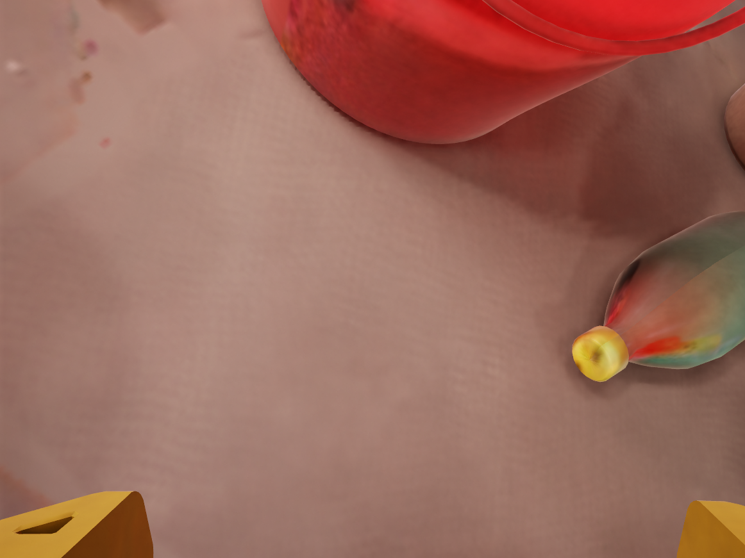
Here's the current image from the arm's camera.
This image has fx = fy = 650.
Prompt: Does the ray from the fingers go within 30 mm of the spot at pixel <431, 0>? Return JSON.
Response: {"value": false}

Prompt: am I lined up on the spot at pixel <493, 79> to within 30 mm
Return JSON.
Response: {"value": false}

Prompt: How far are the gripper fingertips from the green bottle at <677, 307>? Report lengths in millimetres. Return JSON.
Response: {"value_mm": 351}

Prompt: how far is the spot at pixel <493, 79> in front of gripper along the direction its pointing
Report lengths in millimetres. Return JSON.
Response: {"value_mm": 277}

